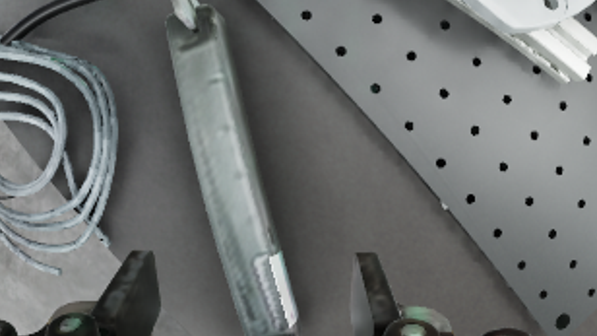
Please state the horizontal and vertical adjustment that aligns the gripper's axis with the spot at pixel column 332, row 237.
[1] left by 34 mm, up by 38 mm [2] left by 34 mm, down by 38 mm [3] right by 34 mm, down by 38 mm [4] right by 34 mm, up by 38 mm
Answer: [3] right by 34 mm, down by 38 mm
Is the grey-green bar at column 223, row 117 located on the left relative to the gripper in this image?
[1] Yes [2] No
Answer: [1] Yes
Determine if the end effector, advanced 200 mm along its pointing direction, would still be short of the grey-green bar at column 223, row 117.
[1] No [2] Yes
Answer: [1] No
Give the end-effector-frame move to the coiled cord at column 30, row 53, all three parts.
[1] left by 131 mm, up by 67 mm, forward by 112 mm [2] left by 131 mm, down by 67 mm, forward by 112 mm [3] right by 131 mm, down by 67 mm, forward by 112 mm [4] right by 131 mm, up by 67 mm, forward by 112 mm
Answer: [1] left by 131 mm, up by 67 mm, forward by 112 mm
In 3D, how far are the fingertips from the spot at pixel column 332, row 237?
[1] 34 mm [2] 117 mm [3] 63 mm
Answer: [2] 117 mm
